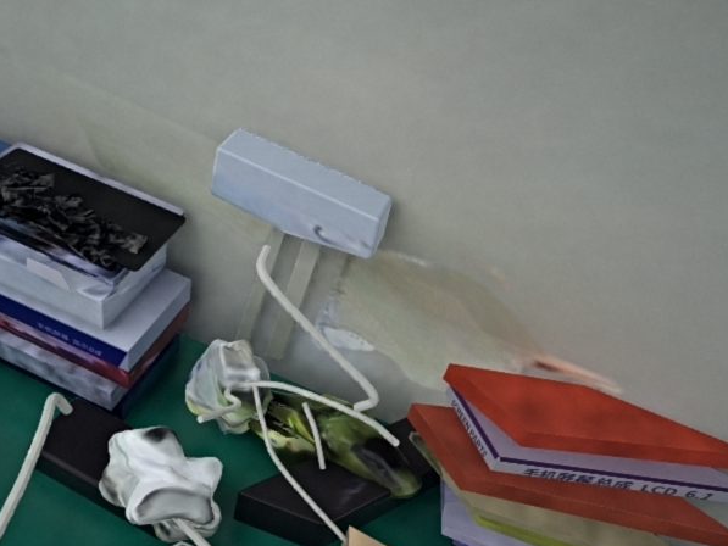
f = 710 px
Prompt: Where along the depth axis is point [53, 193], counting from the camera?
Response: Roughly 0.530 m from the viewpoint.

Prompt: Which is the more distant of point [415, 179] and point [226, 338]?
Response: Point [226, 338] is deeper.

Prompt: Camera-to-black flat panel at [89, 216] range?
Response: About 0.515 m from the camera.

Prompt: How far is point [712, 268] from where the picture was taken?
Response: 0.446 m or so.

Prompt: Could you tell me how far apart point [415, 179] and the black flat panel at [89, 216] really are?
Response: Best guess: 0.241 m.

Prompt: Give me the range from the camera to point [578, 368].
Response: I'd estimate 0.527 m.

